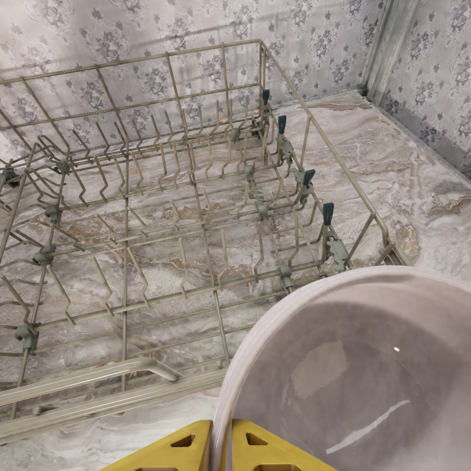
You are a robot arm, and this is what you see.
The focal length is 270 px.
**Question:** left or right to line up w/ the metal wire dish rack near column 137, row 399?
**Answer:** Left

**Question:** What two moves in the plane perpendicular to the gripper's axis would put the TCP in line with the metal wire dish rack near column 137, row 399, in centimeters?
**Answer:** 6.0 cm to the left, then 6.7 cm down

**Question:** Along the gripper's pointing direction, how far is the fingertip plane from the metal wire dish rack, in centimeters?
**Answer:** 8.0 cm

